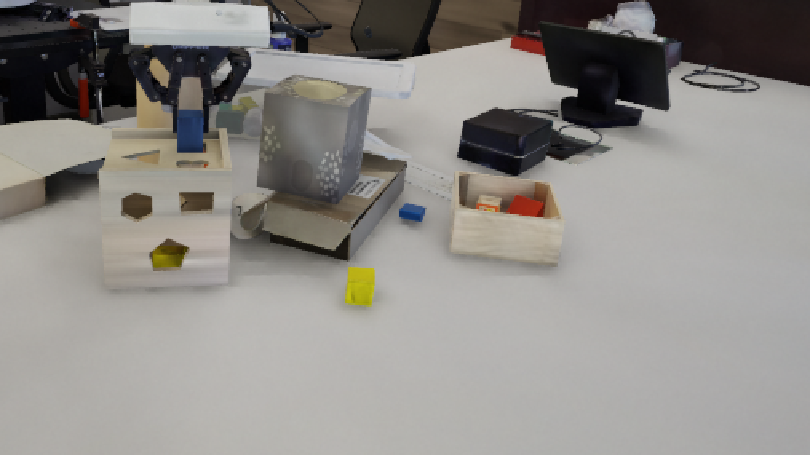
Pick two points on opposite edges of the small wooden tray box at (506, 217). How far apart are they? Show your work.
Physical size ≈ 14.5 cm
Opposite edges: (449, 210), (565, 225)
Size in the image = √((565 - 449)² + (225 - 210)²) = 117 px
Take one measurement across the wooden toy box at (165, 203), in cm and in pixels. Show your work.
Physical size ≈ 19.4 cm
Opposite edges: (165, 127), (165, 286)
Size in the image = 286 - 127 = 159 px
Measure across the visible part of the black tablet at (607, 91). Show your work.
Physical size ≈ 19.3 cm
Opposite edges: (602, 32), (610, 127)
Size in the image = √((610 - 602)² + (127 - 32)²) = 95 px
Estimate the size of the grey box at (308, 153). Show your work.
Physical size ≈ 16.2 cm
Opposite edges: (303, 196), (319, 78)
Size in the image = √((319 - 303)² + (196 - 78)²) = 119 px
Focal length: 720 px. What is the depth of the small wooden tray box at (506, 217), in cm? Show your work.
Distance = focal length × physical size / size in the image = 720 × 14.5 / 117 = 89.2 cm
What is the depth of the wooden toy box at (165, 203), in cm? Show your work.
Distance = focal length × physical size / size in the image = 720 × 19.4 / 159 = 87.8 cm
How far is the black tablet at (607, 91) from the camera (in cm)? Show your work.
Distance = focal length × physical size / size in the image = 720 × 19.3 / 95 = 146.3 cm
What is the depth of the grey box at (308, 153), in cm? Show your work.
Distance = focal length × physical size / size in the image = 720 × 16.2 / 119 = 98.0 cm
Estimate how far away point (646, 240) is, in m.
0.975
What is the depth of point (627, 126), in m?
1.457
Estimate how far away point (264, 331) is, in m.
0.735
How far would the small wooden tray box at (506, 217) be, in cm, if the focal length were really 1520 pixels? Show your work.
Distance = focal length × physical size / size in the image = 1520 × 14.5 / 117 = 188.4 cm
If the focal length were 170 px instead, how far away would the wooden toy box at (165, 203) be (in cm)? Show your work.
Distance = focal length × physical size / size in the image = 170 × 19.4 / 159 = 20.7 cm
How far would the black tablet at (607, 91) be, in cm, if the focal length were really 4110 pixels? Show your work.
Distance = focal length × physical size / size in the image = 4110 × 19.3 / 95 = 835.0 cm
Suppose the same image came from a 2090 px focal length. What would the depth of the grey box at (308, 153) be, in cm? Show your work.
Distance = focal length × physical size / size in the image = 2090 × 16.2 / 119 = 284.5 cm
